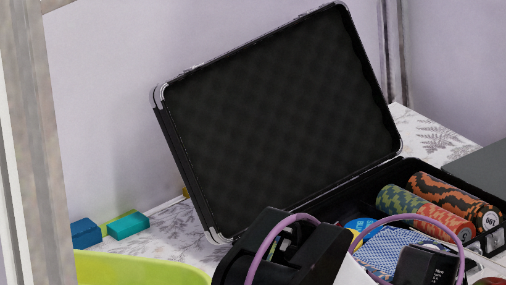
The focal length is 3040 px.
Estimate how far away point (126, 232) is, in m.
3.760
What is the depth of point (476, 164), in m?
3.796
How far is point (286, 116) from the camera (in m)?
3.722
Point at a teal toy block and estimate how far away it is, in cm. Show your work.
Position in the image: (135, 221)
Edge pixels: (108, 234), (147, 217)
Span in pixels = sqrt((147 - 108)^2 + (234 - 217)^2) = 43 px
Actual span ≈ 5.3 cm
Depth = focal length * actual span / span in pixels = 3040 * 5.3 / 43 = 374.7 cm
